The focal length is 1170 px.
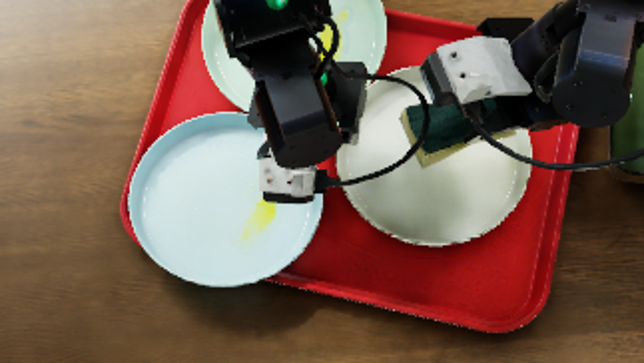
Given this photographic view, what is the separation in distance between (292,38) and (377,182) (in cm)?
24.6

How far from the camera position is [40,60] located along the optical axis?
119.4 cm

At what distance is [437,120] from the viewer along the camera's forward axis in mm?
1065

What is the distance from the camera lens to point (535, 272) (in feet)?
3.605

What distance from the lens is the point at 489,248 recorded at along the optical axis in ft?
3.638

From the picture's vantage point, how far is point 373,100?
1158 millimetres

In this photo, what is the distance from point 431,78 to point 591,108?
136mm

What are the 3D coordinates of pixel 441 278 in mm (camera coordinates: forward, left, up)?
(1100, -110, -90)

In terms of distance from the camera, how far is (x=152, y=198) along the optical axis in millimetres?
1120

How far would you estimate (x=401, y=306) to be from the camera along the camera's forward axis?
1075 mm

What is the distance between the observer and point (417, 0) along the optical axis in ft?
3.956

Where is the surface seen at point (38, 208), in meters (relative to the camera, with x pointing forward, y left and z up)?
(1.137, 0.280, -0.027)

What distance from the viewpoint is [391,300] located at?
3.560 feet

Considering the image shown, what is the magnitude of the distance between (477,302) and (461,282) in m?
0.023

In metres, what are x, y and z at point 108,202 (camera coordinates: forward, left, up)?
(1.137, 0.210, -0.021)
